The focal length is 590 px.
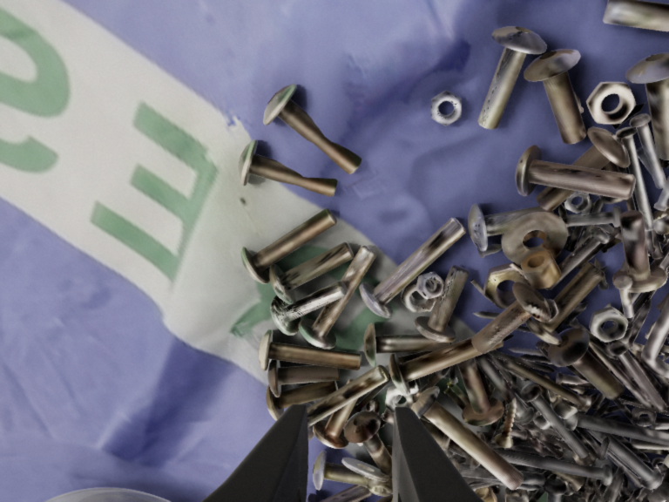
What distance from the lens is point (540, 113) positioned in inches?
5.63

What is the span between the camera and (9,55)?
161 mm

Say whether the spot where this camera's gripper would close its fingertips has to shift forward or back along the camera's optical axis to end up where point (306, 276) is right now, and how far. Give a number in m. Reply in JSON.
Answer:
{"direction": "forward", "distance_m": 0.052}

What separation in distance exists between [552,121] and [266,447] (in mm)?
104

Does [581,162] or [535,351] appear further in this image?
[535,351]

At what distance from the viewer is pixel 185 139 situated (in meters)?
0.16

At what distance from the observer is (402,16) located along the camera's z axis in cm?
13.3

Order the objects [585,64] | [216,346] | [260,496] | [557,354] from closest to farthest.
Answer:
1. [260,496]
2. [585,64]
3. [557,354]
4. [216,346]

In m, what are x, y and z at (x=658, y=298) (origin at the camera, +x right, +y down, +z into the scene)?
(0.086, 0.013, 0.157)

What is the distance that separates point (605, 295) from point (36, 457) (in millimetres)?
209

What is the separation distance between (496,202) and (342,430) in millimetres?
88

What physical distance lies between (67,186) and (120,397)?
7.5 cm

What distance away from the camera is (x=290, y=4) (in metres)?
0.14

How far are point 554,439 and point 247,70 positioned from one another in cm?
13.9

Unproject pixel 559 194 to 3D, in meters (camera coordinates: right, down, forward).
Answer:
(0.055, -0.014, 0.143)

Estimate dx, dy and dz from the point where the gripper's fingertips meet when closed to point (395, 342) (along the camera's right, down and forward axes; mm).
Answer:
(14, -8, 56)

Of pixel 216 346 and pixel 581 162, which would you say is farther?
pixel 216 346

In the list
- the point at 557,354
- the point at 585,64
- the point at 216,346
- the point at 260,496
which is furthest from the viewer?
the point at 216,346

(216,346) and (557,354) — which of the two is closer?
(557,354)

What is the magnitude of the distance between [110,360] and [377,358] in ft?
0.30

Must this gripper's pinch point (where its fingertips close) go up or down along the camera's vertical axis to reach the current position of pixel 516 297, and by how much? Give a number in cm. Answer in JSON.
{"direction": "up", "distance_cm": 2.3}

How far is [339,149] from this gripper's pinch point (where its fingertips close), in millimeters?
71

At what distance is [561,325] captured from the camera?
162mm

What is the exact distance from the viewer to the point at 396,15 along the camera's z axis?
134 mm

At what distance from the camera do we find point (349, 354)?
0.18m

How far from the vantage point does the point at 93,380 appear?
0.667 ft

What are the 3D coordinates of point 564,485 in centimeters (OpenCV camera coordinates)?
(7.1, 7.2, 18.0)
